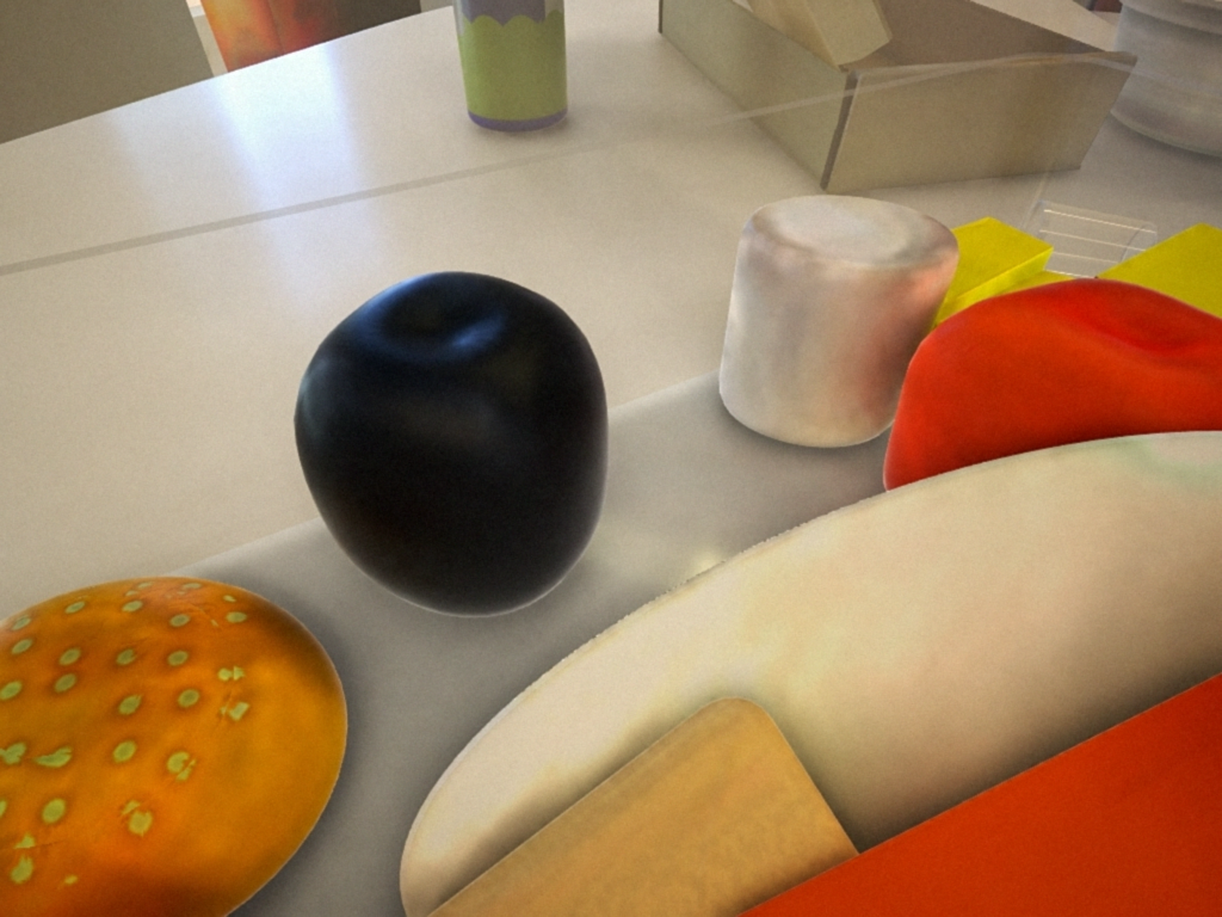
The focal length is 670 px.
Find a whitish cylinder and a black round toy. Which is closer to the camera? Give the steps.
Whitish cylinder: at (858, 271), depth ≈ 13.3 cm
Black round toy: at (392, 426), depth ≈ 9.6 cm
Depths: 9.6 < 13.3
Closer: black round toy
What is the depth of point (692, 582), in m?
0.100
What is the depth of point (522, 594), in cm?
11.7
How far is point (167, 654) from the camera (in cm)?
10.0
